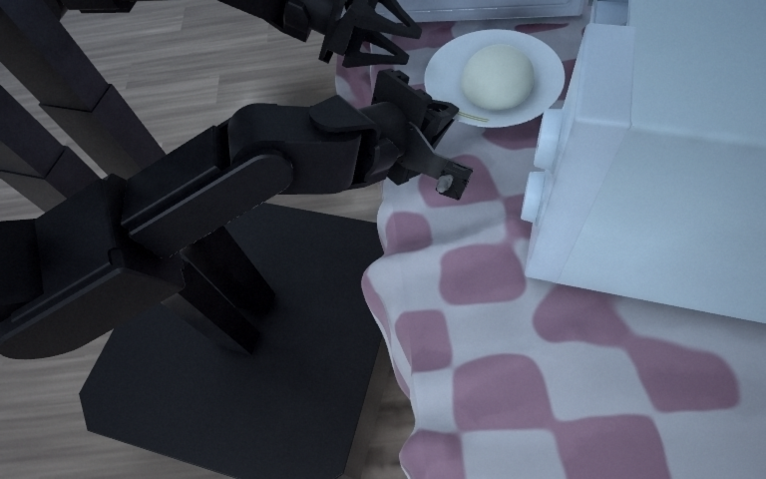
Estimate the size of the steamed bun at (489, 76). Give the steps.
Actual span ~ 8.0 cm
Opposite edges: (462, 76), (534, 76)
Apparent span = 534 - 462 = 72 px
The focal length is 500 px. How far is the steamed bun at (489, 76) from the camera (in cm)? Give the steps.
Distance = focal length * actual span / apparent span = 500 * 8.0 / 72 = 55.6 cm
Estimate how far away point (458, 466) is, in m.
0.458
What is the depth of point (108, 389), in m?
1.067
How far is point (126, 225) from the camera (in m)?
0.421
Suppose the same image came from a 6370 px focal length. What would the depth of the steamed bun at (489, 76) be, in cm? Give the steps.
Distance = focal length * actual span / apparent span = 6370 * 8.0 / 72 = 707.8 cm
